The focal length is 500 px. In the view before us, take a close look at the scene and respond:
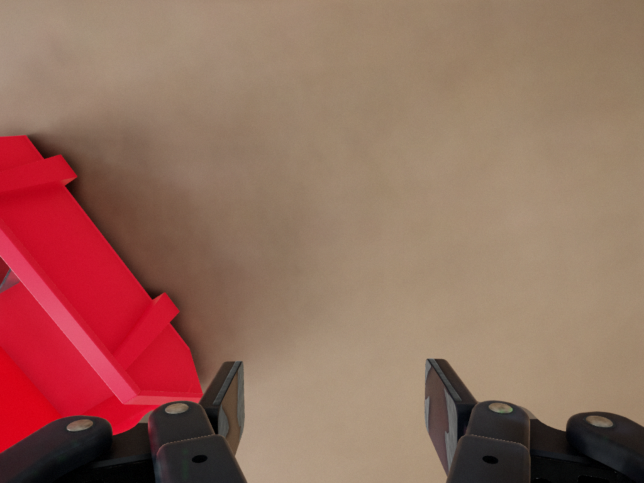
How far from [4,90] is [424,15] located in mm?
214

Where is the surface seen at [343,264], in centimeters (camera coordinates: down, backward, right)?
(1.3, -27.4, 1.2)

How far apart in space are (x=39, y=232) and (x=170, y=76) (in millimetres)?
97

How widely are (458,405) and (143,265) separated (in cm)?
20.9

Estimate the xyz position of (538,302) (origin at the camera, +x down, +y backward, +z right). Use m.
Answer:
(0.034, -0.277, 0.121)

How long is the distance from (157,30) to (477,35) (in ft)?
0.512

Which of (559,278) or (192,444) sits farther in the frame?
(559,278)

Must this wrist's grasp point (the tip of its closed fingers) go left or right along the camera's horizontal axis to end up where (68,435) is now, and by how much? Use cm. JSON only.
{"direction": "left", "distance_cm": 5.3}

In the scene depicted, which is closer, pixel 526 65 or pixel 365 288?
pixel 526 65

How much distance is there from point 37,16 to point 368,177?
0.597 ft

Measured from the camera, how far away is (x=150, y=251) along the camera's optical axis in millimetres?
274

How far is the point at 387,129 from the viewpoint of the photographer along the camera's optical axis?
0.833ft

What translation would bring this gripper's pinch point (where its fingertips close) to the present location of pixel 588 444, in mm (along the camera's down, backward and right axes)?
(-6, 60, 48)

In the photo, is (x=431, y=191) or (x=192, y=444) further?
(x=431, y=191)

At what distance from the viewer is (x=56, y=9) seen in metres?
0.242

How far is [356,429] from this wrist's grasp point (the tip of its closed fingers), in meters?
0.162

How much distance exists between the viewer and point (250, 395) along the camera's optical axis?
297 mm

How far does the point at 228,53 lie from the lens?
0.246m

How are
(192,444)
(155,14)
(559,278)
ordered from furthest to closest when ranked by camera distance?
(559,278), (155,14), (192,444)

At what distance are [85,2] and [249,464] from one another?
0.274 meters

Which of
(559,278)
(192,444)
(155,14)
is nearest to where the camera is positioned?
(192,444)

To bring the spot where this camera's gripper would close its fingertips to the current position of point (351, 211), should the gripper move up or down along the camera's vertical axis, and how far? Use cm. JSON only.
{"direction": "up", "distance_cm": 6.1}

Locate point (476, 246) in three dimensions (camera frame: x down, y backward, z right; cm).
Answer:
(0.3, -26.9, 8.4)

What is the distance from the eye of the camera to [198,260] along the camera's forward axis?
0.275m

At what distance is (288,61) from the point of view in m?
0.246

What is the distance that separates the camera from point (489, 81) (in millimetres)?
246

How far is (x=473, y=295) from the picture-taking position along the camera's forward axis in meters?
0.277
